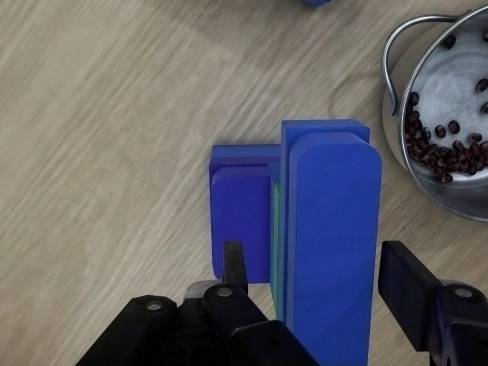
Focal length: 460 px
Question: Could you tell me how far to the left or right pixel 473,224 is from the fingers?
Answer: right 14.1 cm

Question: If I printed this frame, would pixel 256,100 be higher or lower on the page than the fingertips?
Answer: higher

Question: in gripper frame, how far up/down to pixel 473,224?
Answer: down 4.0 cm

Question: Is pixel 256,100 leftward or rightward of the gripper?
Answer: left

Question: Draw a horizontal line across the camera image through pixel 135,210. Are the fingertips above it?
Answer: no

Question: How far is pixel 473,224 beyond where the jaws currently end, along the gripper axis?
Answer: 13.9 cm

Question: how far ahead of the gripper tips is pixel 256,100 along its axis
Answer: 14.0 cm

